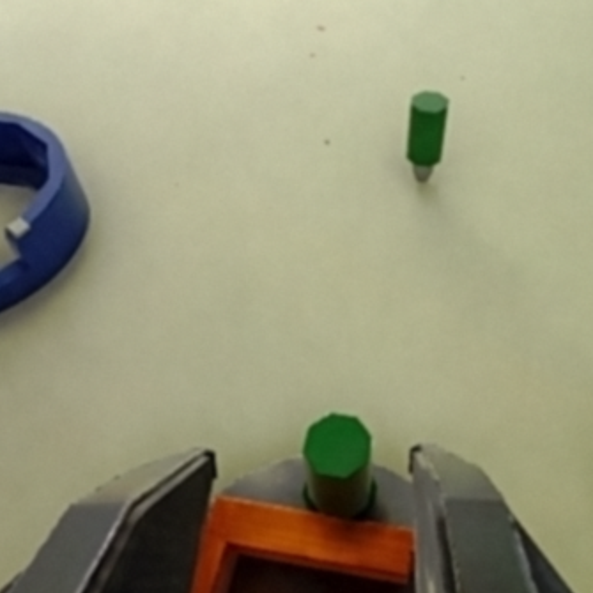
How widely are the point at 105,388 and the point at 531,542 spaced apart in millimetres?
115

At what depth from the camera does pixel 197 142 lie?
21.2 cm

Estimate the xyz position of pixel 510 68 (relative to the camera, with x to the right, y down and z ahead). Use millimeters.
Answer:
(86, -91, 229)

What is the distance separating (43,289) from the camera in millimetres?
175

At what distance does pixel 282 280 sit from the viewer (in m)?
0.170

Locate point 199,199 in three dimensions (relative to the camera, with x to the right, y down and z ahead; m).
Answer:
(-0.029, -0.031, 0.194)

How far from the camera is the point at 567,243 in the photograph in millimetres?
170

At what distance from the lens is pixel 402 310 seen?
16.0 centimetres

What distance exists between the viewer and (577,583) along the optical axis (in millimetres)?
117

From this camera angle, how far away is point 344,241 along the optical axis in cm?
17.8

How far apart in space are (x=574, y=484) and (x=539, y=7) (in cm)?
22.0

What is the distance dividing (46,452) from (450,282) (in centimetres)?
10.8

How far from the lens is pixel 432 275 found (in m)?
0.167

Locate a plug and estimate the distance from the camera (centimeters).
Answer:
(328,446), 10.0 centimeters
